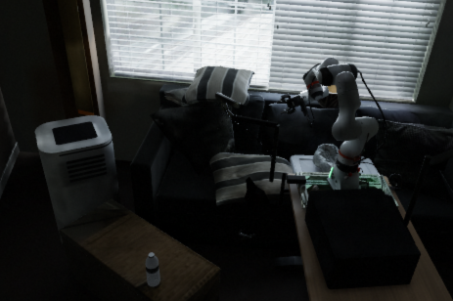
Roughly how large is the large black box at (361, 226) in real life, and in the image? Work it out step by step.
Real size ≈ 46.1 cm
Endpoints: (359, 188), (365, 287)
Size in the image = √((365 − 359)² + (287 − 188)²) = 99 px
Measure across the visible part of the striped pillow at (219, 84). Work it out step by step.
Real size ≈ 39.8 cm
Endpoints: (191, 84), (249, 86)
Size in the image = √((249 − 191)² + (86 − 84)²) = 58 px
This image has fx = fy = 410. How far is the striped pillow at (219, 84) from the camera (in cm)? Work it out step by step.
Depth = focal length × real size ÷ size in the image = 410 × 39.8 ÷ 58 = 281.3 cm
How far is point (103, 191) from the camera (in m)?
2.587
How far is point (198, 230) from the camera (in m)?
2.760
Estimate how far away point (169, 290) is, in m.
2.043
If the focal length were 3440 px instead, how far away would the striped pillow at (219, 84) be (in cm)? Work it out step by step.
Depth = focal length × real size ÷ size in the image = 3440 × 39.8 ÷ 58 = 2360.6 cm
